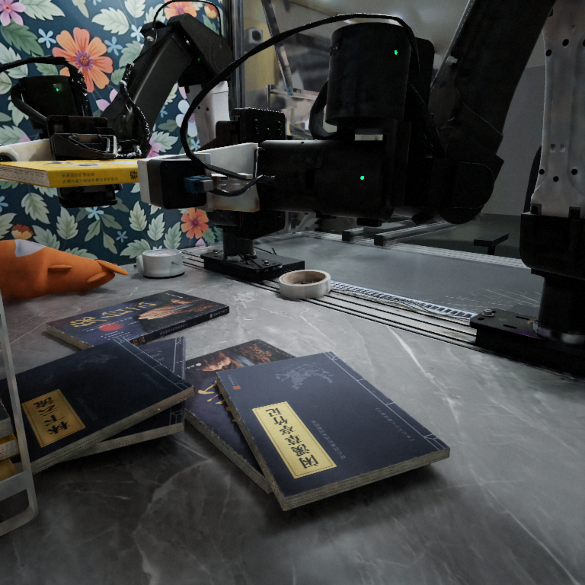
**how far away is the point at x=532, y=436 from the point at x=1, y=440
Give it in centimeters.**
About 39.7 centimeters, straight-line.

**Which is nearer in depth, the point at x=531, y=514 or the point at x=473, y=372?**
The point at x=531, y=514 is nearer the lens.

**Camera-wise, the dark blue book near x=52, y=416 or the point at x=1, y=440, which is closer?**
The point at x=1, y=440, it seems.

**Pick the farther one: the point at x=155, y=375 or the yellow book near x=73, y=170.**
The point at x=155, y=375 is the farther one.

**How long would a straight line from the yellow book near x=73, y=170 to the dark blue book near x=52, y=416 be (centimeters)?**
19.8 centimeters or so.

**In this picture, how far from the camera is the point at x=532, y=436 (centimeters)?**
Around 36.3 centimeters.

